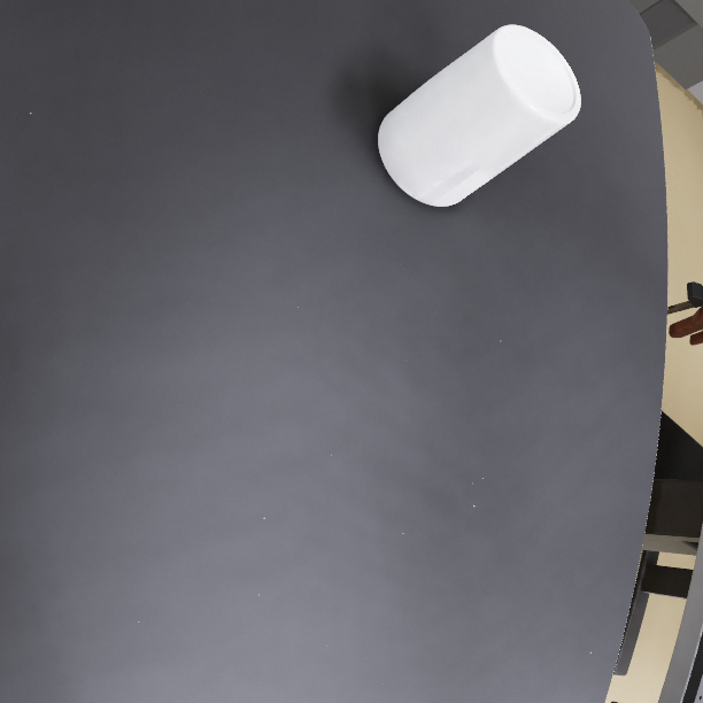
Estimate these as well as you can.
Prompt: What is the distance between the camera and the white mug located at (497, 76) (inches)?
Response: It's about 11.8 inches away.

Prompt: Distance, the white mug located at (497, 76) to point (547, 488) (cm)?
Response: Roughly 29.2 centimeters in a straight line.

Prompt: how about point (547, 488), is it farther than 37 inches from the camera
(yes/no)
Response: No

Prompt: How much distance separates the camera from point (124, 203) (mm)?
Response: I'd estimate 318 millimeters.

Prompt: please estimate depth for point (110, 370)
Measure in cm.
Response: Around 29.9 centimeters.

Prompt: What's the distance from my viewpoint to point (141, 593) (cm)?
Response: Estimated at 28.5 centimeters.

